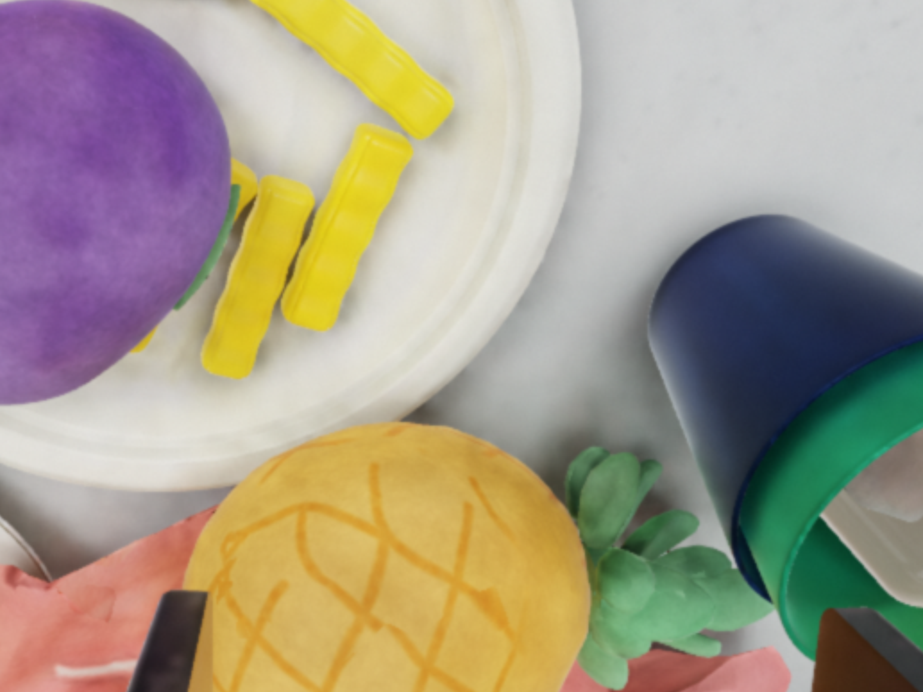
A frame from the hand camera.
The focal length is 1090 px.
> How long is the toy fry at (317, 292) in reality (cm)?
It measures roughly 5.1 centimeters.
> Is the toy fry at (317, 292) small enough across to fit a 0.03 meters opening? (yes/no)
yes
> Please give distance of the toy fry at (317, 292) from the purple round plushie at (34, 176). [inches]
About 3.6 inches, straight-line.
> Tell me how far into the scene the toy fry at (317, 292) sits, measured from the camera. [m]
0.261 meters from the camera.
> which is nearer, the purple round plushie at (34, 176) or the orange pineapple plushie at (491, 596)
The purple round plushie is the nearer one.
